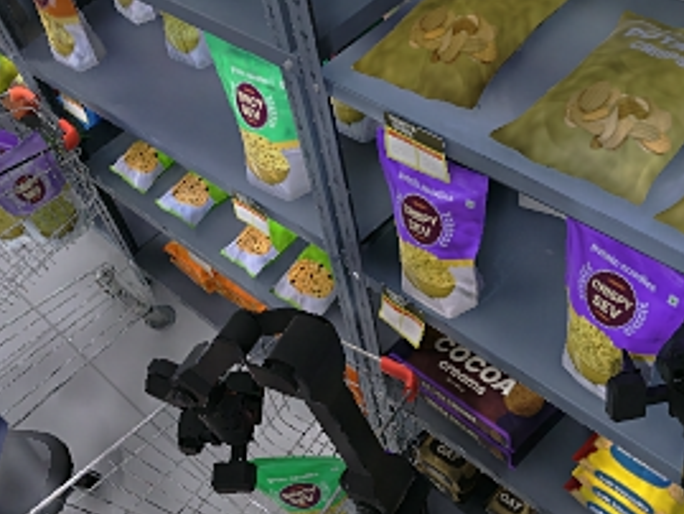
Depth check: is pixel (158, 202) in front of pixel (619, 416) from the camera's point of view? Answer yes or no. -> no
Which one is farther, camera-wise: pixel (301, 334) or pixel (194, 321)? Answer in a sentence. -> The more distant is pixel (194, 321).
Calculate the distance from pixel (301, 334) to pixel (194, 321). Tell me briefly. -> 1.78 m
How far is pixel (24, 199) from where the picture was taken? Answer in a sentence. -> I'd estimate 2.00 m.
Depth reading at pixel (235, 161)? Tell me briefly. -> Looks like 1.62 m.
